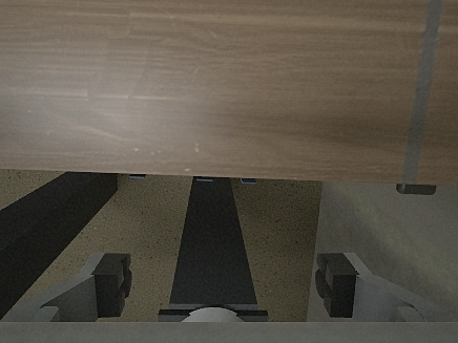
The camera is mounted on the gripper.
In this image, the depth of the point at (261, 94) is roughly 42 centimeters.
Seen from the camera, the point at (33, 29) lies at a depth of 40 centimeters.
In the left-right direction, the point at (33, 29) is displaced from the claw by 25 centimeters left.
